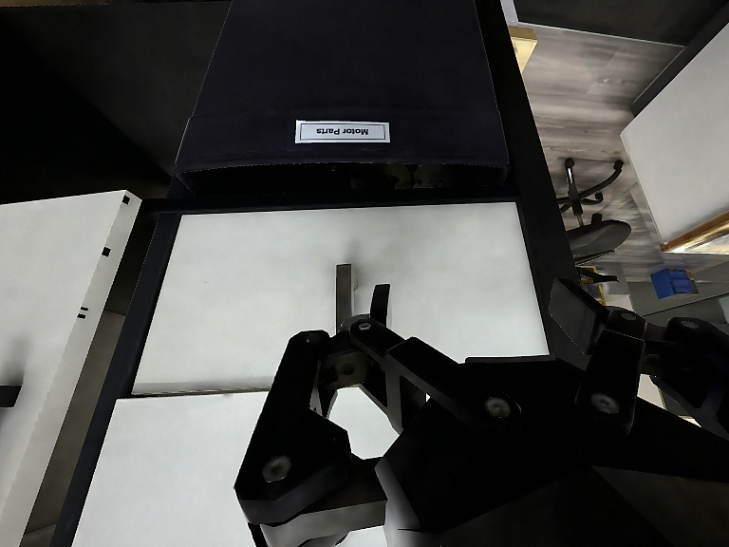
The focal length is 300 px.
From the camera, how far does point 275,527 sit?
64 mm

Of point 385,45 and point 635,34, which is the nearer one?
point 385,45

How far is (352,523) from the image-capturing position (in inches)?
2.63

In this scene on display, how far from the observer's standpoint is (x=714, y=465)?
0.051m

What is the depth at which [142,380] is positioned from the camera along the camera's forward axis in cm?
26.4

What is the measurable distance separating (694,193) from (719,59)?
1.745 feet

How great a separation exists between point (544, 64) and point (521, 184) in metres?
1.534

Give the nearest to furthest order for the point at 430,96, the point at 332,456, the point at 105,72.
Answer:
the point at 332,456 < the point at 430,96 < the point at 105,72

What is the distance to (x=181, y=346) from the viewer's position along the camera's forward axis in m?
0.270

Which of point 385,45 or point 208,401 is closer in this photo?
point 208,401

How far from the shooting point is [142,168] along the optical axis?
0.743m

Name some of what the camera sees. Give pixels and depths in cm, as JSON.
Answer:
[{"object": "swivel chair", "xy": [600, 254], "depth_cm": 153.5}]

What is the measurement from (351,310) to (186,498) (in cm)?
16.1

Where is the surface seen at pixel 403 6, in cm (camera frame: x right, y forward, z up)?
(5.5, 37.0, 33.7)

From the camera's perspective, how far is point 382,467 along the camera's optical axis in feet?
0.222

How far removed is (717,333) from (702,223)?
161.0 centimetres

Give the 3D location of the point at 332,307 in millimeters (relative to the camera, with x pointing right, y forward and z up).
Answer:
(-23, 262, -29)

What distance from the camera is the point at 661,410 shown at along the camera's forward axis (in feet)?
0.212
